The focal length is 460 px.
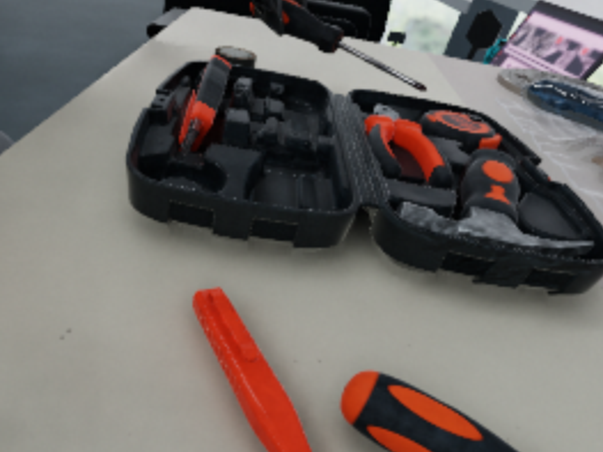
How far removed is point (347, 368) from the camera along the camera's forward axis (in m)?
0.204

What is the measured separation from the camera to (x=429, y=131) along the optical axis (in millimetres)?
424

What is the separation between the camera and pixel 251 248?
26.1cm

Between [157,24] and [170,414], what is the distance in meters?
2.105

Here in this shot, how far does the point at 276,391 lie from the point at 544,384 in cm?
13.5

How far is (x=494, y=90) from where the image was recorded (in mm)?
715

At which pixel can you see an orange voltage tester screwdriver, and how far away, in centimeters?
(278, 418), 15.6 centimeters

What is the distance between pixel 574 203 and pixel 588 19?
877mm

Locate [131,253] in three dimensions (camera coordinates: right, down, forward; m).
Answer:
(-0.093, 0.016, 0.230)

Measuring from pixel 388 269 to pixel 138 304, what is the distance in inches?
5.73

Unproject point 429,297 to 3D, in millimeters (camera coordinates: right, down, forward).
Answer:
(63, 43, 266)

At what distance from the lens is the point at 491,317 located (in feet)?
0.868

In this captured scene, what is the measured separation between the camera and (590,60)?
1.020 m

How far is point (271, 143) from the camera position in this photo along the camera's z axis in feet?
1.130

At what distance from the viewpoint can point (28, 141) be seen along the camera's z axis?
303mm
